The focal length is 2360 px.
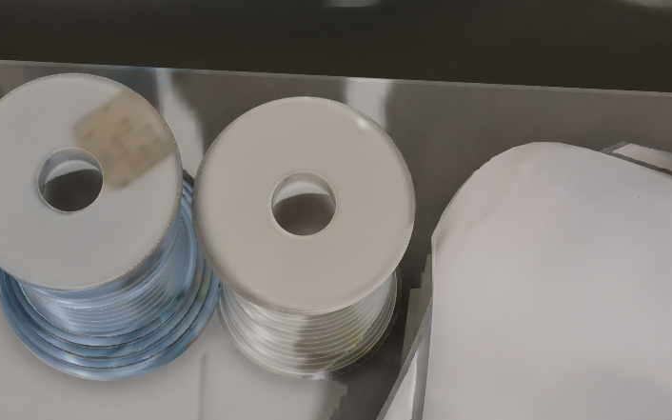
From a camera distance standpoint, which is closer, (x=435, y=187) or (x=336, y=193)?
(x=336, y=193)

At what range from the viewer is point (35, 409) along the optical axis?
2.163 feet

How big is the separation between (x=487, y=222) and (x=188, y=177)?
4.73 inches

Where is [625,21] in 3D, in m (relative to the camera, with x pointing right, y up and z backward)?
(0.092, 0.060, -0.748)

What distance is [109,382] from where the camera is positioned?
26.03 inches

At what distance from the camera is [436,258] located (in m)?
0.584

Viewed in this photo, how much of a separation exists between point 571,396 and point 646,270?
0.037 m

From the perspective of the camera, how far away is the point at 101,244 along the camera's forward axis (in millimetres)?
561

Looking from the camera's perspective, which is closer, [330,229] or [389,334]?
[330,229]

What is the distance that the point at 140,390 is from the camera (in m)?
0.661

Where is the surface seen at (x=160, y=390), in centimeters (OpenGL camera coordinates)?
(-4.9, -5.0, -66.1)

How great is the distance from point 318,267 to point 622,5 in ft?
0.686

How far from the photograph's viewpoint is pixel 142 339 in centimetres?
64.3

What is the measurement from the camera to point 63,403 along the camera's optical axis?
66.0 cm

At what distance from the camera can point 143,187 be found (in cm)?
56.4

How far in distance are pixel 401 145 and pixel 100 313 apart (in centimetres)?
11.2

